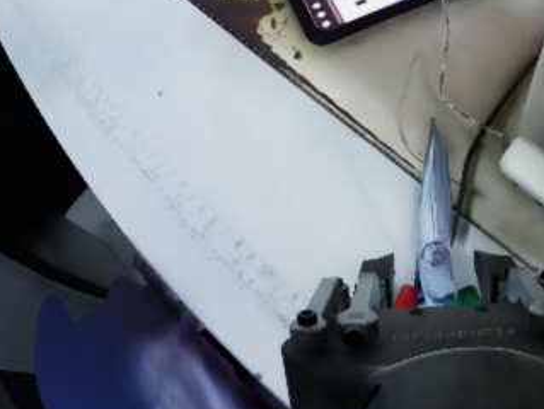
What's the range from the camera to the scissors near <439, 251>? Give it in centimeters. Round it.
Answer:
The depth is 22 centimeters.
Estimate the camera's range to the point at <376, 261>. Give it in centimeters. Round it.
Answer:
The camera is 19 centimeters from the point at <376, 261>.
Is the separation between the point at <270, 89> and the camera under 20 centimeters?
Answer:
No
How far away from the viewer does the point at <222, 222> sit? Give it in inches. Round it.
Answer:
11 inches.
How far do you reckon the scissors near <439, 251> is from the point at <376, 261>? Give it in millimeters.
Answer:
Best guess: 45 millimeters.
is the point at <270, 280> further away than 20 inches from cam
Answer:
No
